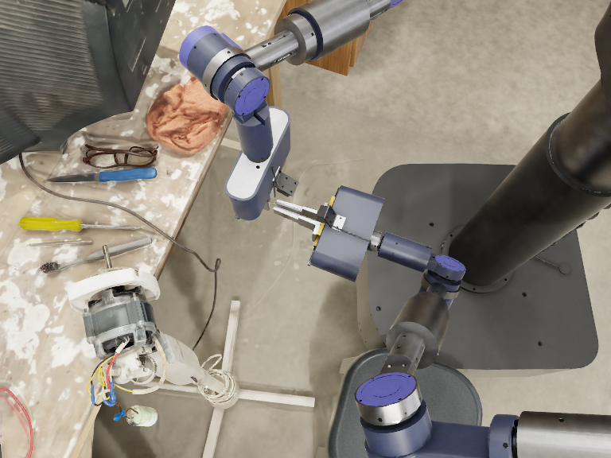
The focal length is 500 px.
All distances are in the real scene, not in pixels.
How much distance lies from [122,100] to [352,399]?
0.801 metres

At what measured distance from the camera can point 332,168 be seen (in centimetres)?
189.8

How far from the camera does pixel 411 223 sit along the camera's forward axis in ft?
4.506

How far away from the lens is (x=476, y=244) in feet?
3.712

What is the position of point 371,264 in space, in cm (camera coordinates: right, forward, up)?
(17.8, 133.1, -9.5)

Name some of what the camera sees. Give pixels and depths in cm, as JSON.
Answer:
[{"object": "blue handled knife", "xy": [95, 176], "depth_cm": 96.0}, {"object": "orange rag", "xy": [200, 115], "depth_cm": 96.9}, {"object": "grey toothbrush", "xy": [51, 268], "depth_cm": 88.0}, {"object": "brown eyeglasses", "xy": [110, 157], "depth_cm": 97.6}, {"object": "yellow handled screwdriver", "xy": [30, 223], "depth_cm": 90.7}]

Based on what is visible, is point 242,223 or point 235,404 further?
point 242,223

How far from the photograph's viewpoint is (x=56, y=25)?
70.5 centimetres

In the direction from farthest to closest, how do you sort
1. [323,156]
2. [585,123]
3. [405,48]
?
[405,48]
[323,156]
[585,123]

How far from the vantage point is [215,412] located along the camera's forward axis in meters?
1.548

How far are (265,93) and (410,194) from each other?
877 millimetres

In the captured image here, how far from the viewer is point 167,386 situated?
1579 millimetres

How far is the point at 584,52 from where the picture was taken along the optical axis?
2094mm

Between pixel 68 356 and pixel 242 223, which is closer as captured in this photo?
pixel 68 356

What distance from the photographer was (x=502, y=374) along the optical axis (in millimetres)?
1407

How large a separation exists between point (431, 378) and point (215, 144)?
2.379 feet

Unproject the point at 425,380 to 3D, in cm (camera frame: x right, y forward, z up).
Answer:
(28.0, 115.8, -35.4)

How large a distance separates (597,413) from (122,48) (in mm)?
1711
